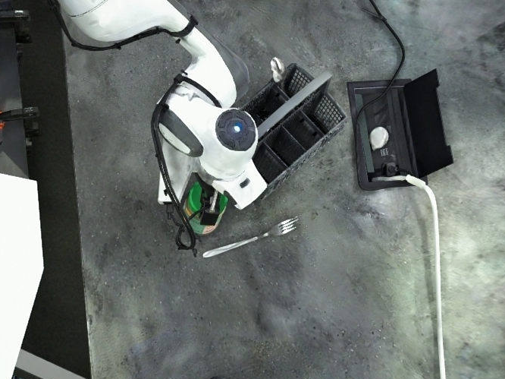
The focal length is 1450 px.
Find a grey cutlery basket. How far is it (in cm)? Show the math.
Position in the image: (299, 148)
Edges: (255, 94), (310, 157)
Apparent size = √((310 − 255)² + (157 − 94)²) = 84 px
True size ≈ 16.2 cm
Distance from the camera = focal length × true size / apparent size = 1450 × 16.2 / 84 = 279.6 cm
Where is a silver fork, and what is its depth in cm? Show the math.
Position in the image: (275, 228)
Edges: (205, 258), (298, 221)
Apparent size = √((298 − 205)² + (258 − 221)²) = 100 px
True size ≈ 19.4 cm
Distance from the camera = focal length × true size / apparent size = 1450 × 19.4 / 100 = 281.3 cm
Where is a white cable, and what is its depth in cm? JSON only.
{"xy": [416, 183], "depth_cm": 285.2}
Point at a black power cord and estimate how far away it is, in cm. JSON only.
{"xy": [387, 25], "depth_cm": 296.2}
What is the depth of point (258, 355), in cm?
272.0
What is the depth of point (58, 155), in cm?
378.2
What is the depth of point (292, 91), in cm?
287.5
